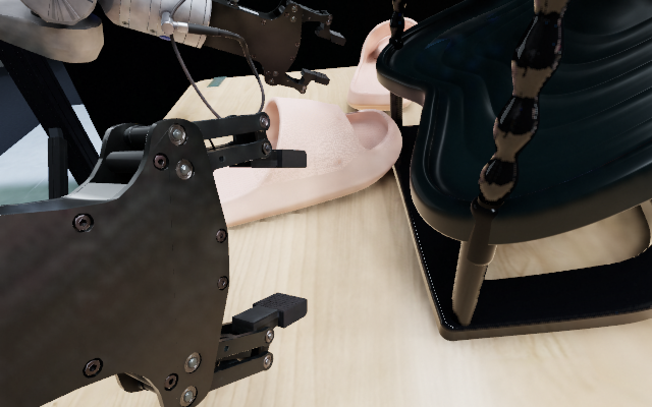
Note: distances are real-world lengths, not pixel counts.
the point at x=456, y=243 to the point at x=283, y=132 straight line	16.6 centimeters
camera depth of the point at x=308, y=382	22.0 centimeters
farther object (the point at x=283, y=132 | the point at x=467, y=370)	the point at x=283, y=132
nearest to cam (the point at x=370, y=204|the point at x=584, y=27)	the point at x=584, y=27
